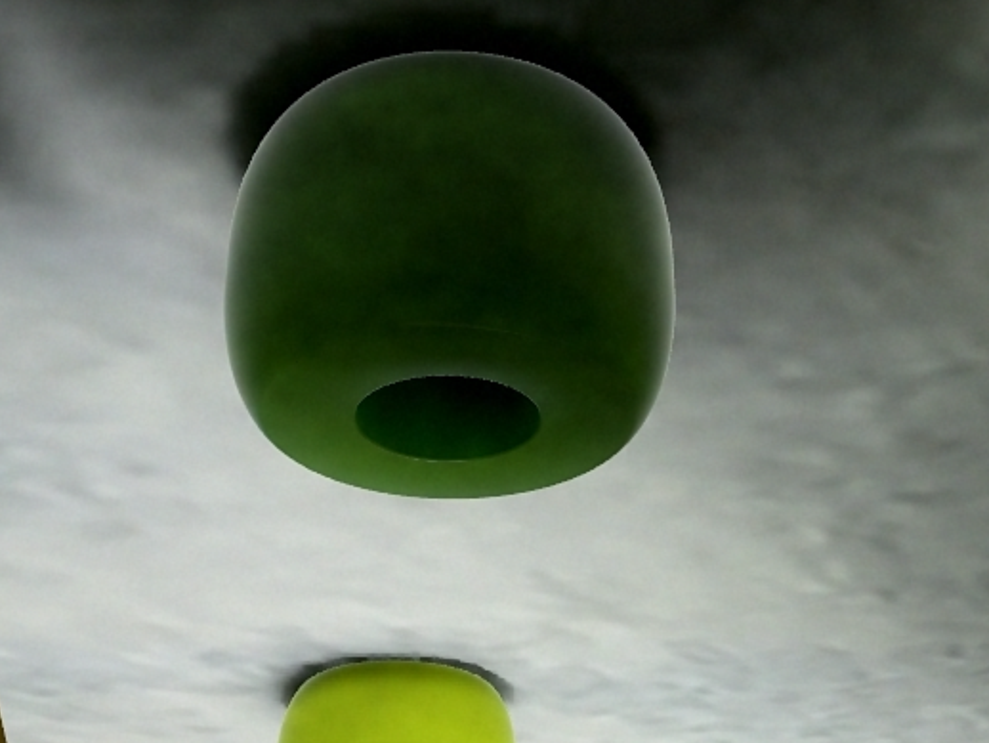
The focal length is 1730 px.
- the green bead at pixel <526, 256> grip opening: 0.027 m
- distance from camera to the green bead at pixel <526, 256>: 0.097 m
